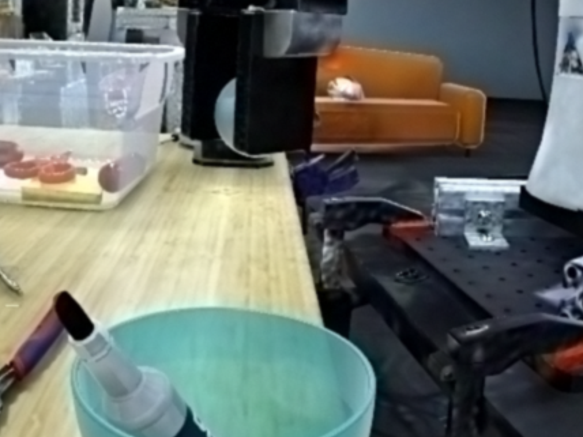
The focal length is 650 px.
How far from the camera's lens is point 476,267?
19.27 inches

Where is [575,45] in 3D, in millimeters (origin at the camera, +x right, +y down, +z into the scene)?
(208, -123, 428)

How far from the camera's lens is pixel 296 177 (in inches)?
37.89

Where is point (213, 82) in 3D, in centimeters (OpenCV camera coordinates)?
(-2.3, -3.8, 18.0)

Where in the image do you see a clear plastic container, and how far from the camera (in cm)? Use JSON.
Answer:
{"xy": [29, 147], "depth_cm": 53.9}

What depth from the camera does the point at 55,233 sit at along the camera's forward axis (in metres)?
0.501

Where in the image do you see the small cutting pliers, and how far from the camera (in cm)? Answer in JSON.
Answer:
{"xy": [48, 332], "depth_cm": 31.4}

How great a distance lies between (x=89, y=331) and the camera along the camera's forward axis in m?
0.125

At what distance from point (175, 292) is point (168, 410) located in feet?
0.913

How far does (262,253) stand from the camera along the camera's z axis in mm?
491

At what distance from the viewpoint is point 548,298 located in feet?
1.403

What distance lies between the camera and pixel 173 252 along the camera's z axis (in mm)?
482

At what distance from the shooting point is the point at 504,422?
0.315 m

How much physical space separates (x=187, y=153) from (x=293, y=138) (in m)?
0.708
